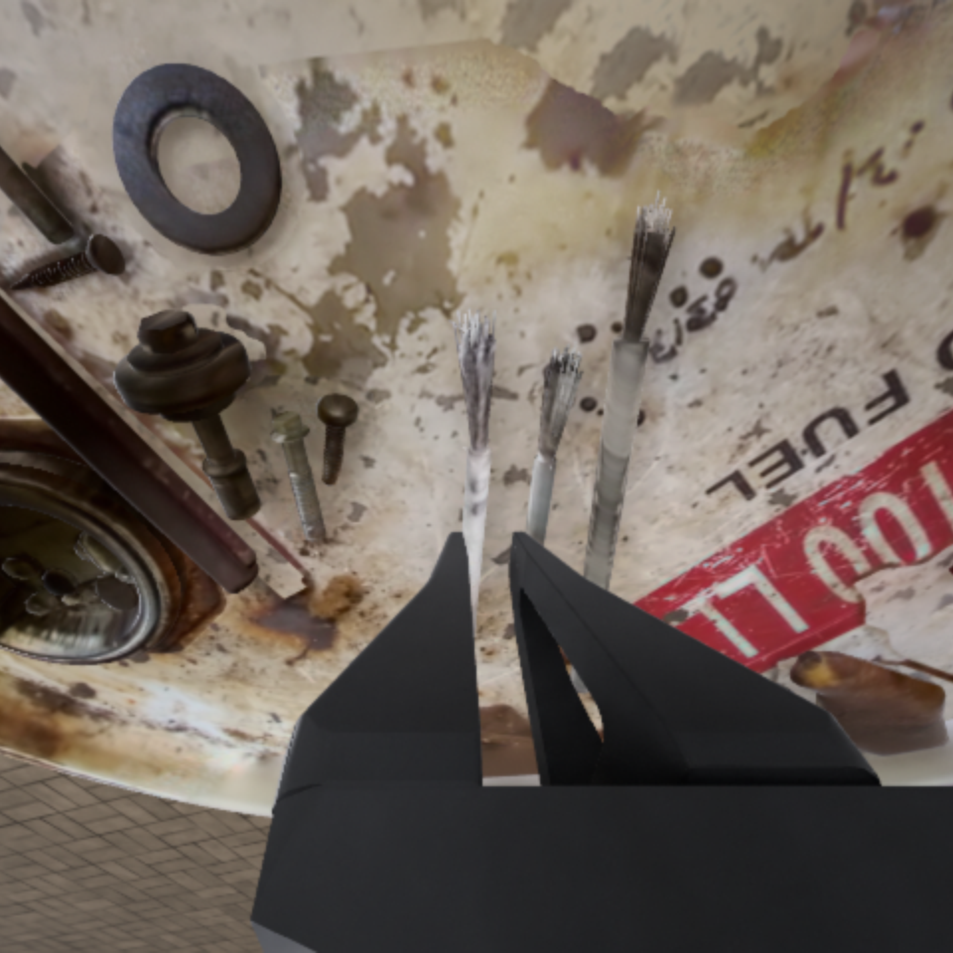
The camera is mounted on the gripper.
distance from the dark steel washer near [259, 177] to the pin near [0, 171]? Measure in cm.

About 4.5 cm

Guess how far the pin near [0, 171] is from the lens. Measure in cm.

About 8.6 cm

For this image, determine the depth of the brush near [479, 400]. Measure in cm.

About 10.9 cm

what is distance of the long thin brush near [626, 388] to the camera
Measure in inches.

About 4.2 in

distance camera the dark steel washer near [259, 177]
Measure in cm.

About 8.9 cm

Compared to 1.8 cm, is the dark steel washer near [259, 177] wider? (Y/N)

Y

